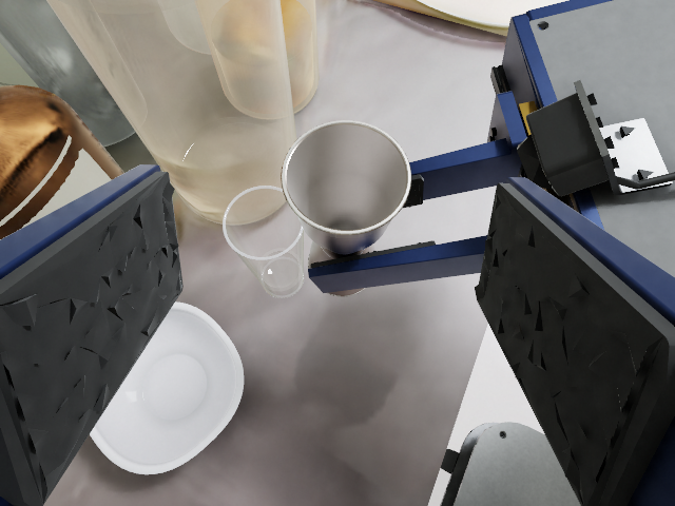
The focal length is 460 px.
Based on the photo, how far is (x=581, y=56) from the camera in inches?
7.15

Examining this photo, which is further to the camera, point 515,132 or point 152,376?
point 152,376

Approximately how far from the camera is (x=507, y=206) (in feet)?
0.26

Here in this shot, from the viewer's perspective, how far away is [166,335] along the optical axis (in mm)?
329

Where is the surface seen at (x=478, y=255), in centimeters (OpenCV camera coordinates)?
(5.3, 0.1, 17.4)

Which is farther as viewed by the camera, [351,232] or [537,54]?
[537,54]

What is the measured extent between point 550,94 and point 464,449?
841 mm

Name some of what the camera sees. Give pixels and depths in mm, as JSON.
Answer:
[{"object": "clear glass", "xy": [264, 252], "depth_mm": 343}, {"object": "steel jigger", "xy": [328, 182], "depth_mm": 183}]

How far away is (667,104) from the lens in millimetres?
168

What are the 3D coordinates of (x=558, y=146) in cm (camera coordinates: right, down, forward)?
(6.9, -3.3, 14.2)

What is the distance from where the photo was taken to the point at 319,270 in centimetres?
18.3

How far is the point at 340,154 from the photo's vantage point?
0.558 ft

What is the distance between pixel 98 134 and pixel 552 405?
16.14 inches

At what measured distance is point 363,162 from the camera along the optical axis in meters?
0.17

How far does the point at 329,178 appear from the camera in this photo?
0.18 meters

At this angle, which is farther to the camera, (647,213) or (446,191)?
(446,191)

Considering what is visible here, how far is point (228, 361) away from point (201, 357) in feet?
0.08
